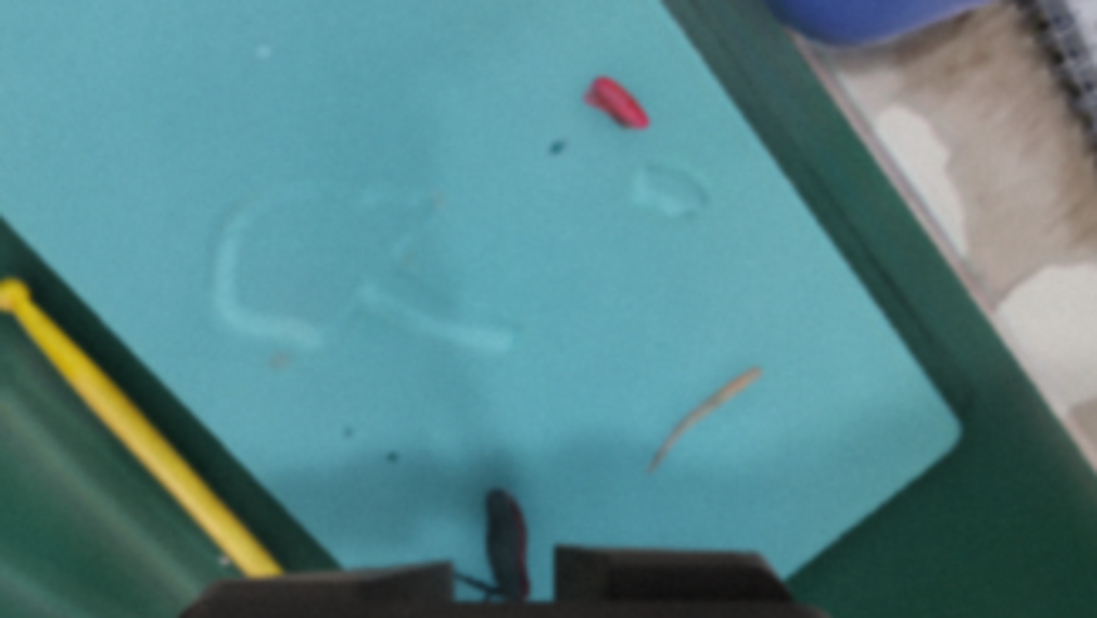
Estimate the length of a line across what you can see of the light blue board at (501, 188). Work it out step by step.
Actual size: about 13.1 cm
Opposite edges: (219, 438), (681, 30)
Size in the image = sqrt((681 - 219)^2 + (438 - 30)^2) = 616 px
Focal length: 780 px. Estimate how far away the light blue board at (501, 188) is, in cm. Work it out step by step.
Distance from the camera = focal length * actual size / size in the image = 780 * 13.1 / 616 = 16.6 cm
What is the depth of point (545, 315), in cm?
17.0
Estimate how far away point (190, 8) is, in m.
0.153
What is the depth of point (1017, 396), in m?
0.194
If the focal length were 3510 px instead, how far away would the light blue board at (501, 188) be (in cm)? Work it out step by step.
Distance from the camera = focal length * actual size / size in the image = 3510 * 13.1 / 616 = 74.6 cm
